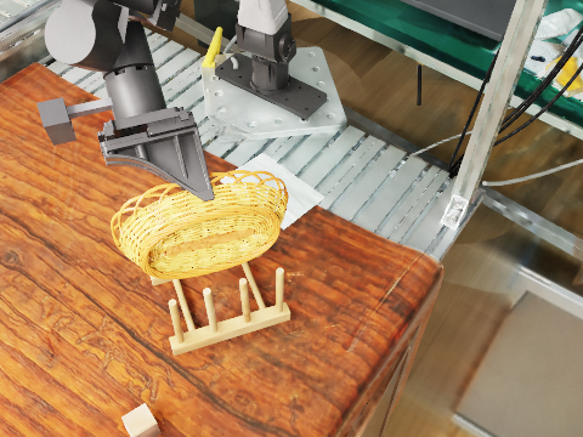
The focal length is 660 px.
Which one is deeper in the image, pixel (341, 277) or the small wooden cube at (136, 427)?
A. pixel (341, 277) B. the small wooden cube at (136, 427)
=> A
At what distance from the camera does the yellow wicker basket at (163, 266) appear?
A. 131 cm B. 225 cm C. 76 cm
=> C
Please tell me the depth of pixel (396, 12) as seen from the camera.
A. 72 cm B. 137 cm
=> B
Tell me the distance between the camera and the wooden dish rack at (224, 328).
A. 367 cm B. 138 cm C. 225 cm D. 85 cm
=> D
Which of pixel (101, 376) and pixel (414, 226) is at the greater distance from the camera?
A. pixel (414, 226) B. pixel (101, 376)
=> A
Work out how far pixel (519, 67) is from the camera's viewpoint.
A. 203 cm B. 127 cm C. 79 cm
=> C
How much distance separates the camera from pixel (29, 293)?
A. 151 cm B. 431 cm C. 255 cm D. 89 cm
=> D
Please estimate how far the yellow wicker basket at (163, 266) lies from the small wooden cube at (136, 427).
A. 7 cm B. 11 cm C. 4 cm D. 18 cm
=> D
